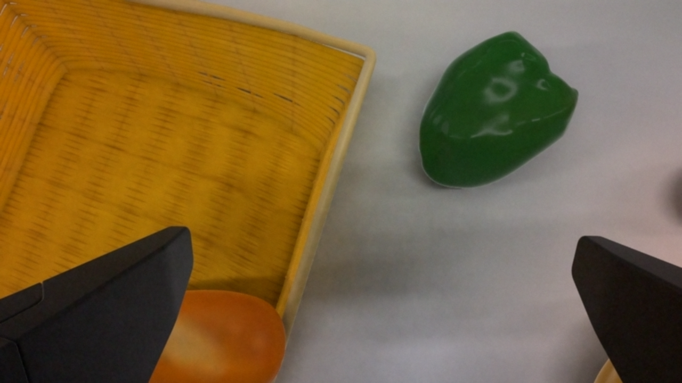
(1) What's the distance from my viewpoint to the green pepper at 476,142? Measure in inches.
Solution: 10.6 in
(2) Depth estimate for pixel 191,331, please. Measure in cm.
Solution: 26.3 cm
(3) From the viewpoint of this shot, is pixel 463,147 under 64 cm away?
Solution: Yes
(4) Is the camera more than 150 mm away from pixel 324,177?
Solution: Yes
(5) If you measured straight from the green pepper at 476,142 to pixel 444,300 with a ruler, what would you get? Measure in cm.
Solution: 11.7 cm
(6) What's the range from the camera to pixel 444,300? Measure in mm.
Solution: 326 mm
